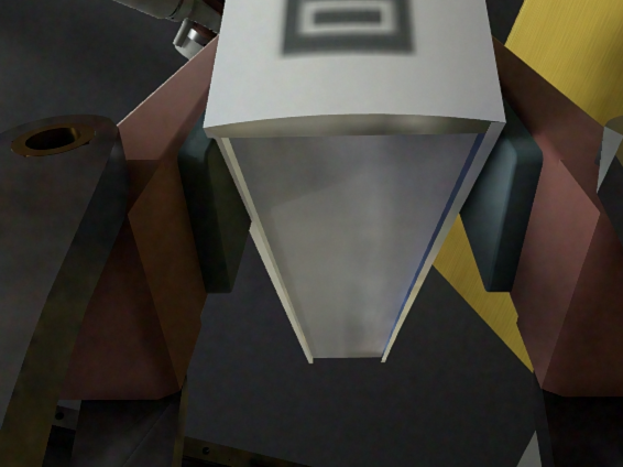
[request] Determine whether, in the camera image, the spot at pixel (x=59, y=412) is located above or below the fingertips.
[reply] The spot at pixel (x=59, y=412) appears below the fingertips in the camera image.
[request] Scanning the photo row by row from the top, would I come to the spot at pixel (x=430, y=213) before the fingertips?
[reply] No.
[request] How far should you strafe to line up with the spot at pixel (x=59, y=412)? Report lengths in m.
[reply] I'd say 0.235 m left.
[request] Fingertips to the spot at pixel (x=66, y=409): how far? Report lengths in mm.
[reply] The fingertips are 425 mm from the spot at pixel (x=66, y=409).
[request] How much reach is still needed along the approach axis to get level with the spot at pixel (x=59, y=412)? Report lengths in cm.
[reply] Approx. 13.9 cm.
